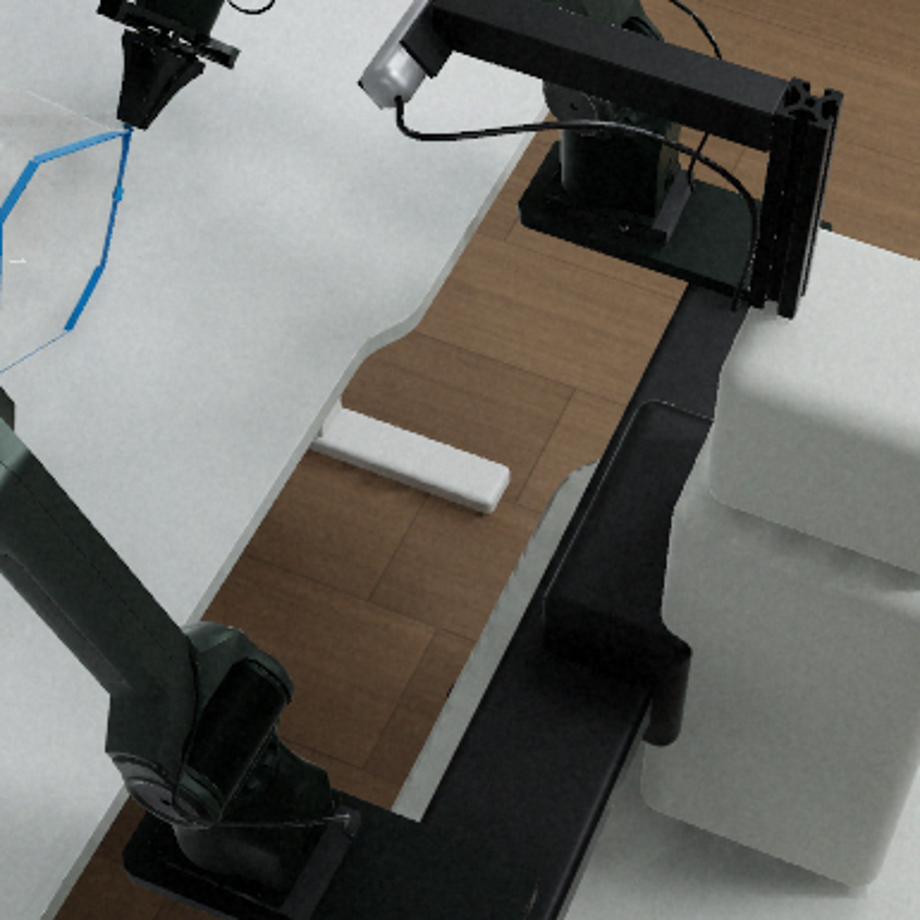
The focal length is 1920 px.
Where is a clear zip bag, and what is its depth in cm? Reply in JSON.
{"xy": [92, 158], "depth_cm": 160.4}
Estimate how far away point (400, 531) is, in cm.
229.8
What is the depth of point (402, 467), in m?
2.32
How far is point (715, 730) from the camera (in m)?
1.38
